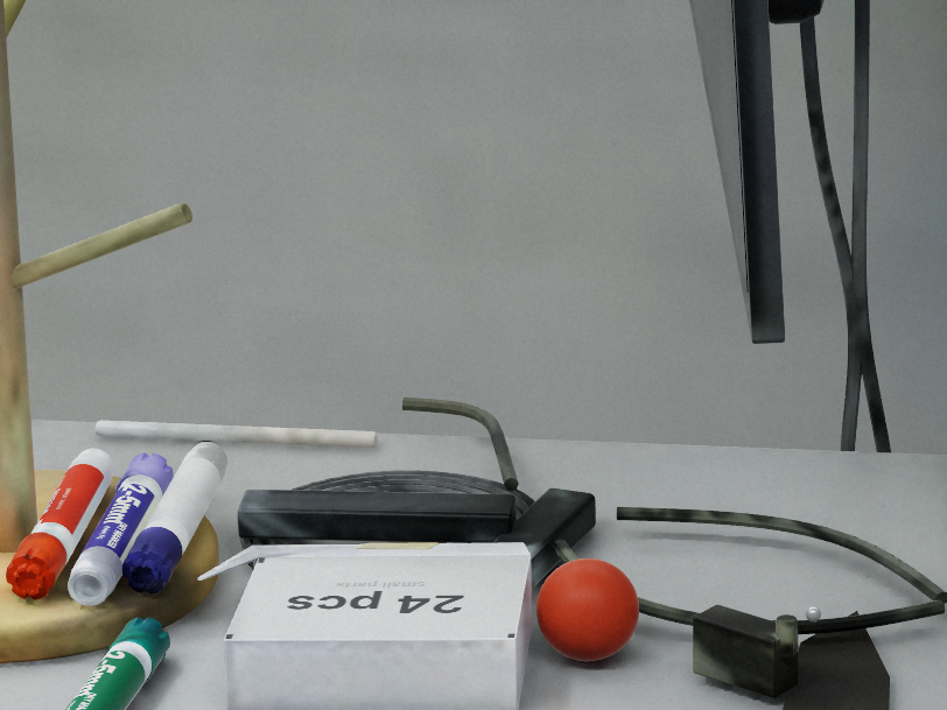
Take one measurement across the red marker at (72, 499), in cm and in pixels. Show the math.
Actual size ~ 1.8 cm
Endpoints: (55, 490), (94, 512)
Size in pixels = sqrt((94 - 55)**2 + (512 - 490)**2) = 45 px
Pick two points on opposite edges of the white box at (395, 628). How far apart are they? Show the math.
Actual size ~ 11.8 cm
Endpoints: (227, 630), (531, 628)
Size in pixels = sqrt((531 - 227)**2 + (630 - 628)**2) = 304 px
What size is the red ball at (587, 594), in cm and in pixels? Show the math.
Actual size ~ 3.9 cm
Endpoints: (587, 558), (587, 661)
Size in pixels = 661 - 558 = 103 px
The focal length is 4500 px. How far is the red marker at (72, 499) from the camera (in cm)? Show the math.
Depth = focal length * actual size / size in pixels = 4500 * 1.8 / 45 = 180.0 cm
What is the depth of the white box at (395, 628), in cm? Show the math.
Depth = focal length * actual size / size in pixels = 4500 * 11.8 / 304 = 174.7 cm
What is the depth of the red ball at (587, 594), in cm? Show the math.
Depth = focal length * actual size / size in pixels = 4500 * 3.9 / 103 = 170.4 cm
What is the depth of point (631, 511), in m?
1.847
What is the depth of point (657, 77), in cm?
247.4
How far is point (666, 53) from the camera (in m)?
2.468
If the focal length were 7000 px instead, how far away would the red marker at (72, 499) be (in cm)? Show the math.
Depth = focal length * actual size / size in pixels = 7000 * 1.8 / 45 = 280.0 cm
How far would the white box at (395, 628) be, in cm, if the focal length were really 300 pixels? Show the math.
Depth = focal length * actual size / size in pixels = 300 * 11.8 / 304 = 11.6 cm
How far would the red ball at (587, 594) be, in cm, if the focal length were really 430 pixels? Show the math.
Depth = focal length * actual size / size in pixels = 430 * 3.9 / 103 = 16.3 cm
